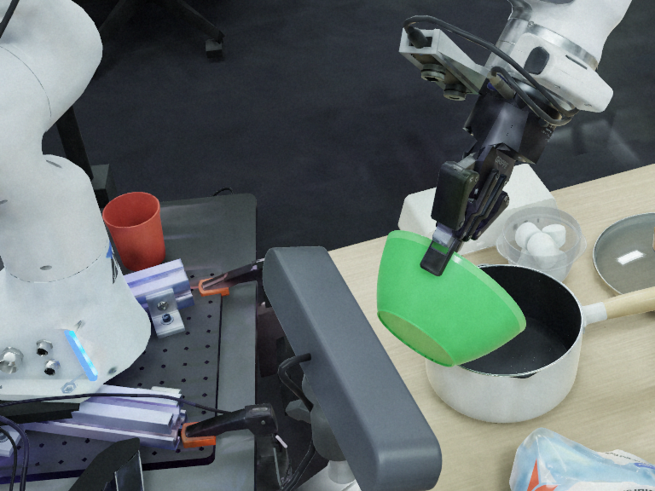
Operator: Which is closer to the camera if you compare the marshmallow at 525,235 and the cable at 24,469?
Robot: the cable
Operator: the depth at the green bowl at 473,329?
Robot: 947 mm
Operator: Looking at this photo, is the red cup at 137,251 farther from the camera than point 5,1?
Robot: yep
Operator: Who's farther from the camera here, point 174,300 or point 390,284?
Robot: point 174,300
Operator: distance camera point 423,330
Robot: 950 mm
Operator: In terms of distance from the camera, does point 477,295 exceed point 47,313?
Robot: nope
